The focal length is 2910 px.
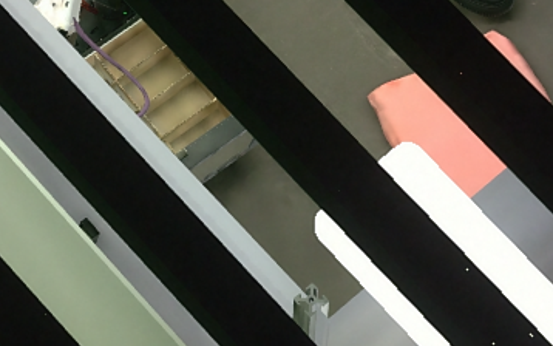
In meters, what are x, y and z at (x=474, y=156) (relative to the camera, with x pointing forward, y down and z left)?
(4.402, -0.025, -0.300)

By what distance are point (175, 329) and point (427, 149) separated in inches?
21.79

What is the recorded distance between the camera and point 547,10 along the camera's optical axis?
4.505 meters

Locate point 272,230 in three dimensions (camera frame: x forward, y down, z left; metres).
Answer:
(4.368, 0.087, 0.006)

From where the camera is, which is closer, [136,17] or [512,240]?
[512,240]

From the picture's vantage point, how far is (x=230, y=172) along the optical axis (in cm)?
440.1

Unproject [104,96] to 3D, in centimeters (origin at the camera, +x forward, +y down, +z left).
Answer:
(350.7, -9.2, 20.8)

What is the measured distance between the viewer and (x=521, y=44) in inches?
176.52

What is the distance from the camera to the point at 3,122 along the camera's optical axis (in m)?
4.085

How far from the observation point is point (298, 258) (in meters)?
4.353

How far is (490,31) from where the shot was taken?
4475 mm

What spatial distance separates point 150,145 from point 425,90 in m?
1.025

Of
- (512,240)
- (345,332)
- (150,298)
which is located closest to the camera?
(345,332)

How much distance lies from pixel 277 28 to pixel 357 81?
5.94 inches

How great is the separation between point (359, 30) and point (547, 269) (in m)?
0.583

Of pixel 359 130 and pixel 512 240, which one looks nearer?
pixel 512 240

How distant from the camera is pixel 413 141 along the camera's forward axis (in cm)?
440.7

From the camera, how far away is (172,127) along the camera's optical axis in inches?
173.99

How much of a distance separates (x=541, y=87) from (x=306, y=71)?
359mm

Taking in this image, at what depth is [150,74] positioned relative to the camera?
4.449 metres

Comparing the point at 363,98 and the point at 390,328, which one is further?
the point at 363,98

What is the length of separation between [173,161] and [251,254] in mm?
143

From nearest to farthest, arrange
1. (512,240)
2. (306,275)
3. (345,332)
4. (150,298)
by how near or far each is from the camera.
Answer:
1. (345,332)
2. (512,240)
3. (150,298)
4. (306,275)
